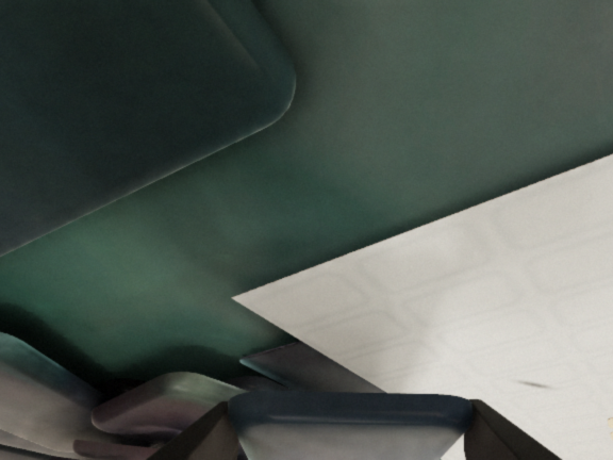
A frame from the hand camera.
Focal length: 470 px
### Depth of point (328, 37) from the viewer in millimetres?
The distance from the camera to point (328, 37) is 75 mm.

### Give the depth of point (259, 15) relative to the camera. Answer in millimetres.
The estimated depth of point (259, 15) from the camera is 71 mm.

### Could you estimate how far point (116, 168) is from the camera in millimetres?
The estimated depth of point (116, 168) from the camera is 91 mm.

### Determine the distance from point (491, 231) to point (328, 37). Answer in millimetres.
The vector from point (491, 231) to point (328, 37) has a length of 59 mm.

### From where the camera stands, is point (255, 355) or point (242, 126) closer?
Between point (255, 355) and point (242, 126), the one more in the foreground is point (242, 126).

